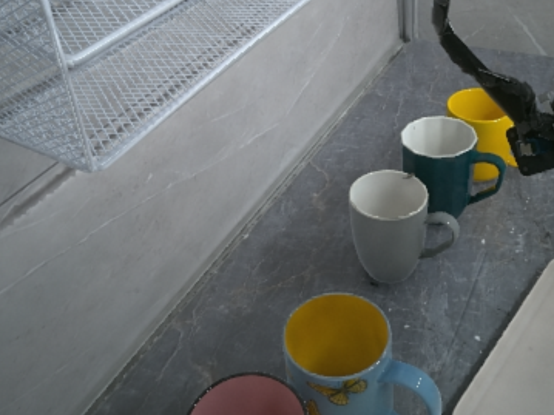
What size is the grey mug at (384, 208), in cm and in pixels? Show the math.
Physical span ≈ 10.7 cm
Edge pixels: (362, 176), (420, 259)
Span in the image = √((420 - 362)² + (259 - 176)²) = 101 px
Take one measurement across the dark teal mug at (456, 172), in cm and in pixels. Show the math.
Physical span ≈ 11.5 cm
Edge pixels: (419, 119), (476, 201)
Span in the image = √((476 - 419)² + (201 - 119)²) = 100 px
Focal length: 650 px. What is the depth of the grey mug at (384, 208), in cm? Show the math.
Depth = focal length × physical span / span in the image = 650 × 10.7 / 101 = 68.9 cm
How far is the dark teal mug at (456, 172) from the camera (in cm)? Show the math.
Depth = focal length × physical span / span in the image = 650 × 11.5 / 100 = 74.8 cm
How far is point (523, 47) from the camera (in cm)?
118.5
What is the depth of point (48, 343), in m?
0.58
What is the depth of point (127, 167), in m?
0.63
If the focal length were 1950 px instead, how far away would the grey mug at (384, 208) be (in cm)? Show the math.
Depth = focal length × physical span / span in the image = 1950 × 10.7 / 101 = 206.6 cm
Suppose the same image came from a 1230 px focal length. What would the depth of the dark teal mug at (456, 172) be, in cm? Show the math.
Depth = focal length × physical span / span in the image = 1230 × 11.5 / 100 = 141.4 cm
